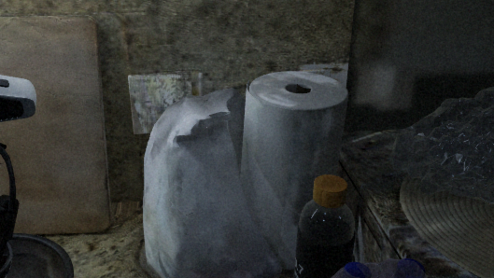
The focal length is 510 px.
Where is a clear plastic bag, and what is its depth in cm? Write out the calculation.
Pixel: (451, 156)
Opposite edges: (461, 195), (479, 91)
Span in pixels = √((479 - 461)² + (195 - 91)²) = 106 px
True span ≈ 16.2 cm
Distance from the camera = focal length · true span / span in pixels = 510 · 16.2 / 106 = 77.9 cm
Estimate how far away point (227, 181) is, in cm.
75.7
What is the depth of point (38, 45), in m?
0.823
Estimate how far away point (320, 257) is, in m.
0.647
